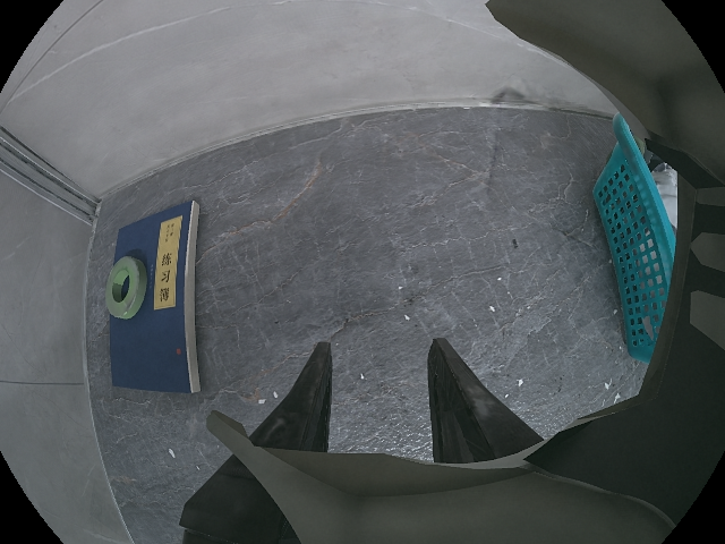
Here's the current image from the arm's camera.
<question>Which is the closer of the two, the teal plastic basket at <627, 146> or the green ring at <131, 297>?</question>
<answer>The teal plastic basket</answer>
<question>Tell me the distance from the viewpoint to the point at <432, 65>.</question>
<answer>24.5 cm</answer>
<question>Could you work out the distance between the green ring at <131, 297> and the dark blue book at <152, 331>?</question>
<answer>4.0 cm</answer>
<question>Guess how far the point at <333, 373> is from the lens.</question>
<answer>20.7 cm</answer>
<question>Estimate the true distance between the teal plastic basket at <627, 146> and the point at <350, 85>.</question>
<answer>28.4 cm</answer>
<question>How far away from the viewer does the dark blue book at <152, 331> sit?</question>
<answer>20.8 cm</answer>
